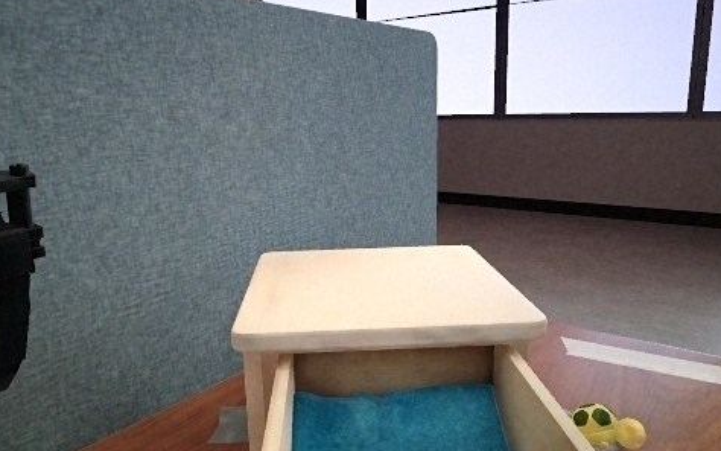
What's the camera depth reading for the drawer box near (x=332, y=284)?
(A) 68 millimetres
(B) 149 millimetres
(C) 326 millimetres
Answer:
C
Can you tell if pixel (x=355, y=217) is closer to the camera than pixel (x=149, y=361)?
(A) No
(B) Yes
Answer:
A
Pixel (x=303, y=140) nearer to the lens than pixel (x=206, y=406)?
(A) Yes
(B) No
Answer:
B
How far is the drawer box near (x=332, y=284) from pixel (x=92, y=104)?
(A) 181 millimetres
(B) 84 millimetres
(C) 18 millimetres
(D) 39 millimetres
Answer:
A
